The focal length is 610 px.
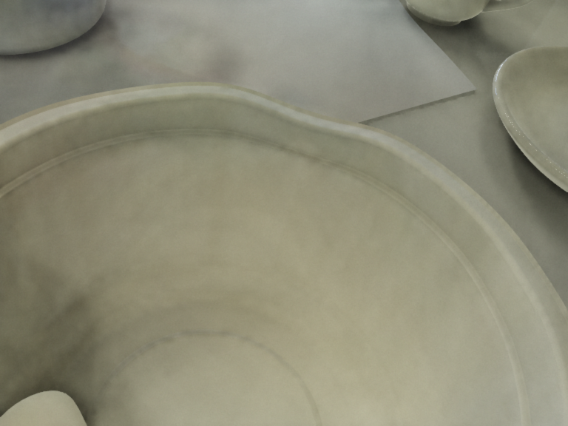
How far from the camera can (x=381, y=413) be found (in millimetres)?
170

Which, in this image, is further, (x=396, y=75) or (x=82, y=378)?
(x=396, y=75)

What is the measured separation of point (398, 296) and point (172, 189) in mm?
72

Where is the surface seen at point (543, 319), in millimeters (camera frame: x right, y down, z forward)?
(59, 24, 138)

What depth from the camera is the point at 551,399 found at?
127mm

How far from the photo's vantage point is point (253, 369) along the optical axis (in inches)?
6.90

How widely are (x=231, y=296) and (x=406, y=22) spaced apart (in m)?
0.212

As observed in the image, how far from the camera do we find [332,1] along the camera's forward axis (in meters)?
0.335

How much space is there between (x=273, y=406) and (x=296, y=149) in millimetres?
73

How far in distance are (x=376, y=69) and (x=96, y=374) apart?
199mm

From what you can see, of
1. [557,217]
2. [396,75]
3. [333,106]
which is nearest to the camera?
[557,217]

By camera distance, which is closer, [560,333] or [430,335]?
[560,333]

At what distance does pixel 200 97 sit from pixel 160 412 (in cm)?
8.6

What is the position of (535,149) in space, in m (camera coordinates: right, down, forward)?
(0.100, -0.025, 0.240)

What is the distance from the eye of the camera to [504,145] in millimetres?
275

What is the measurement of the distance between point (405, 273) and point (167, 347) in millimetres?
71

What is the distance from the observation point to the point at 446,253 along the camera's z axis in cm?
16.1

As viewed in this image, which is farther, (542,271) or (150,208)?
(150,208)

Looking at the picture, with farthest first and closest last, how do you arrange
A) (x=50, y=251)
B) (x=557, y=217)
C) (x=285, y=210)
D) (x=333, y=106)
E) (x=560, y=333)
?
(x=333, y=106) > (x=557, y=217) > (x=285, y=210) > (x=50, y=251) > (x=560, y=333)

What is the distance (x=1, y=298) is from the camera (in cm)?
15.0

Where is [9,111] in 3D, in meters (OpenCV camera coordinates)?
(-0.103, -0.038, 0.228)

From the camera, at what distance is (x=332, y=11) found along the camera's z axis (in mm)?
328

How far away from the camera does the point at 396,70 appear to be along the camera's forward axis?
0.981 ft
